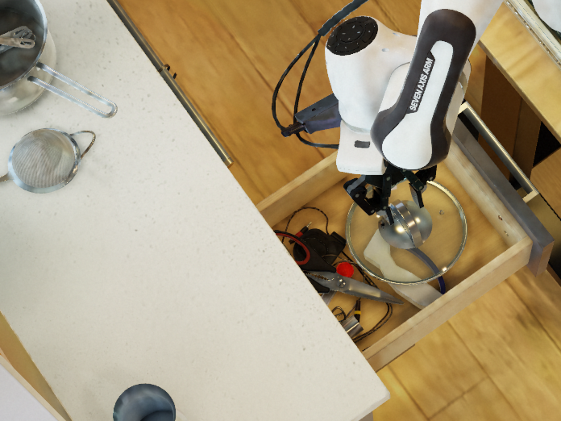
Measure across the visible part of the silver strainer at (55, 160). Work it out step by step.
True size ≈ 8.9 cm
Endpoints: (15, 144), (78, 169)
Apparent size = √((78 − 15)² + (169 − 144)²) = 68 px
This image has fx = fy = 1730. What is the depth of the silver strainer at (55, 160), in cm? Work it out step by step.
Depth = focal length × true size ÷ apparent size = 1730 × 8.9 ÷ 68 = 226.4 cm
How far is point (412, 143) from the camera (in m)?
2.086
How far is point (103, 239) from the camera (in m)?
2.301
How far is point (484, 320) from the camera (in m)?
3.204
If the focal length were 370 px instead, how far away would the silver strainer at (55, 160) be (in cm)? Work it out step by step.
Depth = focal length × true size ÷ apparent size = 370 × 8.9 ÷ 68 = 48.4 cm
